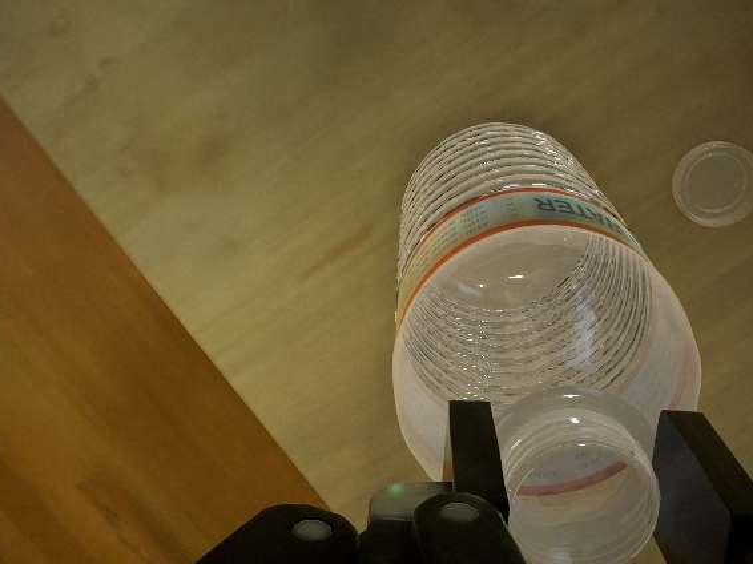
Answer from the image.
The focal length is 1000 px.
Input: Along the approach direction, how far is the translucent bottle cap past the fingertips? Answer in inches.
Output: In the gripper's forward direction, the gap from the tips to the translucent bottle cap measures 7.8 inches.
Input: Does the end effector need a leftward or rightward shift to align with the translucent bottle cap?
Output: To bring the tool in line with the translucent bottle cap, nudge it right.
